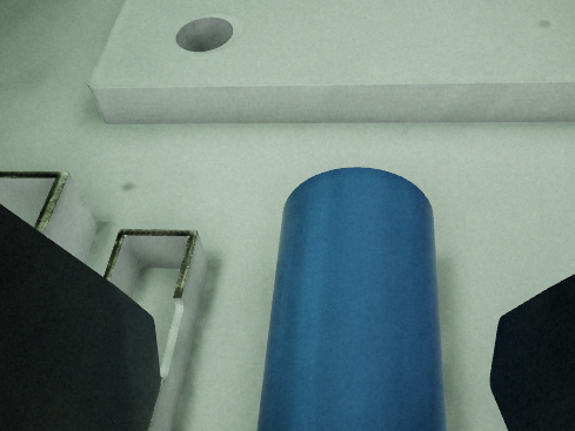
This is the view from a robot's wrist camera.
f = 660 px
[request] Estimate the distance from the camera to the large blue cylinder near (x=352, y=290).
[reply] About 0.111 metres
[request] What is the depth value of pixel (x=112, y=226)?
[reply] About 0.171 metres
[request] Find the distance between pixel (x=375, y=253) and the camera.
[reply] About 0.116 metres
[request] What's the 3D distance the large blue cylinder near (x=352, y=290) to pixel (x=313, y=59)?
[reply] About 0.092 metres
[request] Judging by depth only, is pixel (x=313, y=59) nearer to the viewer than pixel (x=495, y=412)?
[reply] No
